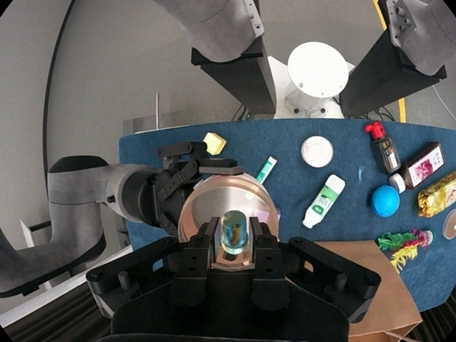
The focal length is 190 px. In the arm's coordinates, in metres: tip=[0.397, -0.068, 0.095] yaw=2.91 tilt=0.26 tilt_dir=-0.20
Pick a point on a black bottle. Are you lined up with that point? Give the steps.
Black bottle: pixel (383, 159)
Where the gripper would land: (238, 224)
Offset right in the image ~ 0.242 m
Offset up in the image ~ 0.046 m
Image right, in the arm's axes = (cos(yaw), sin(yaw)) = (cos(2.91), sin(2.91)) = (-0.973, 0.230)
Image up, in the arm's axes = (-sin(yaw), cos(yaw)) = (-0.230, -0.973)
Move = offset right * image right + offset up * image up = 0.242 * (-0.973, 0.230) + 0.046 * (-0.230, -0.973) = (-0.246, 0.011) m
Goal = tip + move = (0.397, -0.068) + (-0.246, 0.011) = (0.151, -0.057) m
Length of the move = sqrt((-0.246)**2 + 0.011**2) = 0.246 m
Lined up (within 0.02 m)? 0.246 >= 0.02, so no
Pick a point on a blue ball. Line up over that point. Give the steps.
Blue ball: pixel (384, 196)
Where the gripper would land: (238, 224)
Offset right in the image ~ 0.241 m
Offset up in the image ~ -0.023 m (measured in the arm's xy plane; from this camera angle, the point appears above the landing spot)
Image right, in the arm's axes = (cos(yaw), sin(yaw)) = (cos(2.91), sin(2.91)) = (-0.973, 0.230)
Image up, in the arm's axes = (-sin(yaw), cos(yaw)) = (-0.230, -0.973)
Move = offset right * image right + offset up * image up = 0.241 * (-0.973, 0.230) + (-0.023) * (-0.230, -0.973) = (-0.229, 0.078) m
Goal = tip + move = (0.397, -0.068) + (-0.229, 0.078) = (0.168, 0.010) m
Length of the move = sqrt((-0.229)**2 + 0.078**2) = 0.242 m
Lined up before moving (within 0.02 m)? 0.242 >= 0.02, so no
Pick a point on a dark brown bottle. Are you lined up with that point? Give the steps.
Dark brown bottle: pixel (411, 169)
Where the gripper would land: (238, 224)
Offset right in the image ~ 0.315 m
Offset up in the image ~ 0.028 m
Image right, in the arm's axes = (cos(yaw), sin(yaw)) = (cos(2.91), sin(2.91)) = (-0.973, 0.230)
Image up, in the arm's axes = (-sin(yaw), cos(yaw)) = (-0.230, -0.973)
Move = offset right * image right + offset up * image up = 0.315 * (-0.973, 0.230) + 0.028 * (-0.230, -0.973) = (-0.313, 0.045) m
Goal = tip + move = (0.397, -0.068) + (-0.313, 0.045) = (0.084, -0.023) m
Length of the move = sqrt((-0.313)**2 + 0.045**2) = 0.316 m
Lined up (within 0.02 m)? 0.316 >= 0.02, so no
